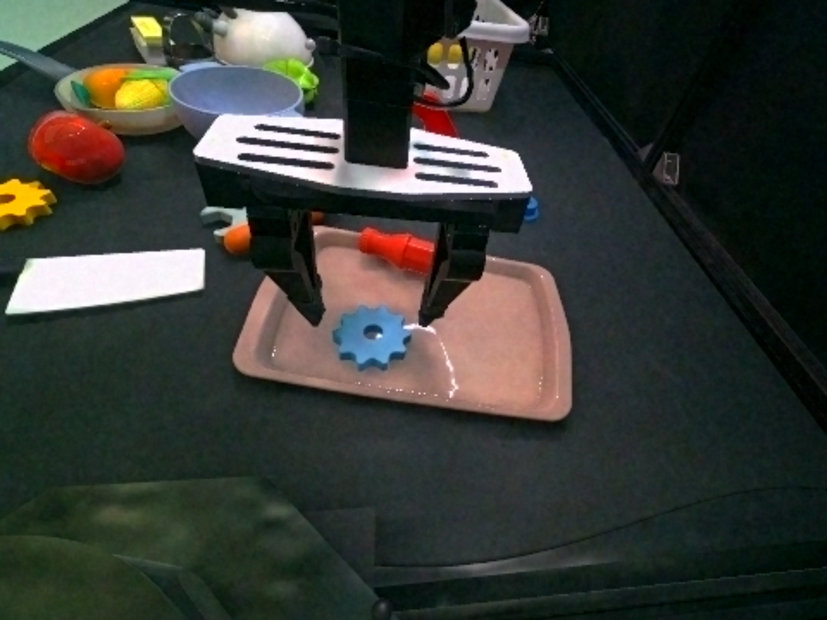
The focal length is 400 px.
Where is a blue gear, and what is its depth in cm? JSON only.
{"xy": [391, 331], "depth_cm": 28.0}
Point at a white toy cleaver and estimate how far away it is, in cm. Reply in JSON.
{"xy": [38, 297], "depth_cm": 25.7}
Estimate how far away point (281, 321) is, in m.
0.281
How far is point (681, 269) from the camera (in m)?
0.409
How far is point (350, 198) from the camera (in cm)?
18.9
